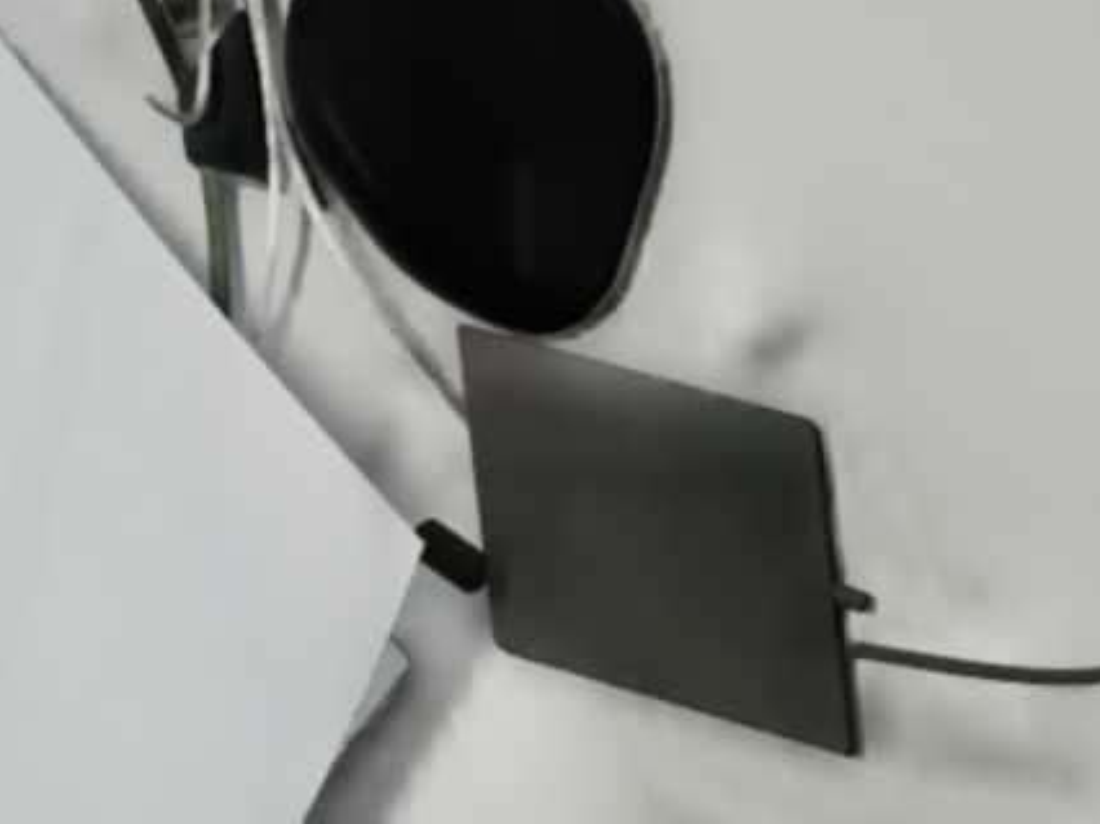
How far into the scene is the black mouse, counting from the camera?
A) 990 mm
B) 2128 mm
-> A
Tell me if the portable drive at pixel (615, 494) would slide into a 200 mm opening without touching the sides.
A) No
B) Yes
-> B
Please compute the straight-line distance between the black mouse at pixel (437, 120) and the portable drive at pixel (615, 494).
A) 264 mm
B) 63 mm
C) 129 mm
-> C
